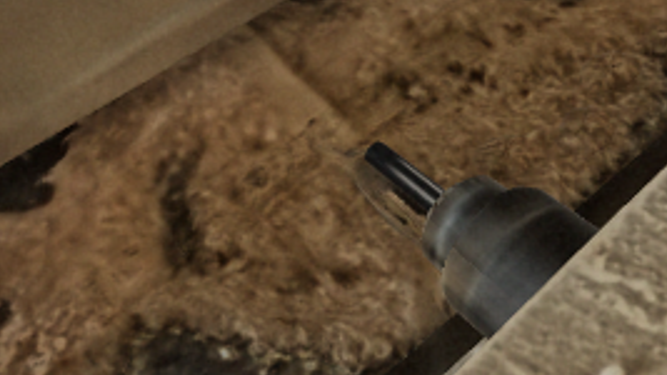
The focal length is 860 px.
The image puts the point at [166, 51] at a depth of 15.1 in.
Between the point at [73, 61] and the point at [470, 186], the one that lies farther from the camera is the point at [73, 61].
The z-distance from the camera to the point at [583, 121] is 13.8 in.
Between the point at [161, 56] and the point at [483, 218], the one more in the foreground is the point at [483, 218].
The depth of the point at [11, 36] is 13.3 in.
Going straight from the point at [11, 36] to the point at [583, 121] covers 8.8 in.
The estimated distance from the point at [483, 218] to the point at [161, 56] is 6.8 in.
